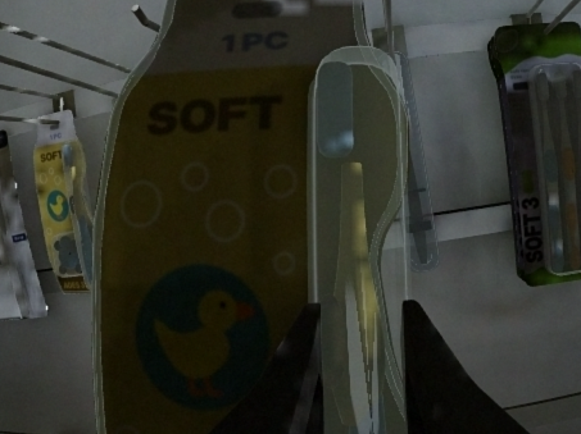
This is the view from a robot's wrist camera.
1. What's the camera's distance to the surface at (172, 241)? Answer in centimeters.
12.8 cm
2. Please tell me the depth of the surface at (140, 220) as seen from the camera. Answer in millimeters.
130 mm
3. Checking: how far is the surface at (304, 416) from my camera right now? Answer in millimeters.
78 mm
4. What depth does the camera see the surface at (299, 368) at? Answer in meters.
0.081 m
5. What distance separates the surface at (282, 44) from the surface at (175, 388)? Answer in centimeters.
9.3 cm
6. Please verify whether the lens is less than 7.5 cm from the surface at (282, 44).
no
